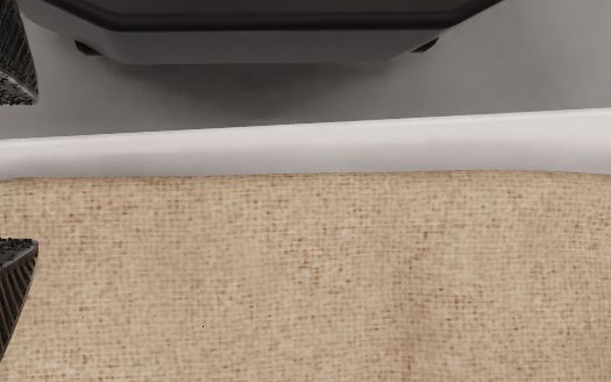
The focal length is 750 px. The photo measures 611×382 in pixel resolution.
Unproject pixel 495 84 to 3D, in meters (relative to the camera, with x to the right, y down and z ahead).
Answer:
(0.277, -0.156, 1.101)

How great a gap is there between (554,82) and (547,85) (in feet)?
0.04

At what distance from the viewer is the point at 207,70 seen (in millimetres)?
1029

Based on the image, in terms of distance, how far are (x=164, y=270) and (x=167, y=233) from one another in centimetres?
1.3

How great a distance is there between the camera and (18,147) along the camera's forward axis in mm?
247

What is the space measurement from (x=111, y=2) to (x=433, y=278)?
1.768 feet

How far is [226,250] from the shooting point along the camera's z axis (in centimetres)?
24.6

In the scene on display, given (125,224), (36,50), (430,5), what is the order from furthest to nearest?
(36,50) > (430,5) > (125,224)

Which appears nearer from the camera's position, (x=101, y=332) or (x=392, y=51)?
(x=101, y=332)

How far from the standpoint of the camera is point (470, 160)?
0.897 feet

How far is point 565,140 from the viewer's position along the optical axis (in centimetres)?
27.9

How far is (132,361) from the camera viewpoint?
9.70 inches

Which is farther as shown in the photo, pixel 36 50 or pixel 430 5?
pixel 36 50

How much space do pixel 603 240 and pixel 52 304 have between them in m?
0.19

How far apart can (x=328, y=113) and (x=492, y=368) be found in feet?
2.70

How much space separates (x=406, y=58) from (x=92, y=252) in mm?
886

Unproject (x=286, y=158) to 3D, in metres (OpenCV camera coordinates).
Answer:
(-0.007, -0.011, 0.262)

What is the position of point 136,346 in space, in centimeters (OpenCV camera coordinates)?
(-5.6, 5.2, 24.7)

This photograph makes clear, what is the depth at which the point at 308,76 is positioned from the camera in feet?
3.46

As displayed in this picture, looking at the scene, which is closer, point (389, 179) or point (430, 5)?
point (389, 179)

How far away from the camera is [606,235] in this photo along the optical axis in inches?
10.59

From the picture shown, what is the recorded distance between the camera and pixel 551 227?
26.3cm

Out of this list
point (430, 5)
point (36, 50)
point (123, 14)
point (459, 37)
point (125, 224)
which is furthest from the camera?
point (459, 37)
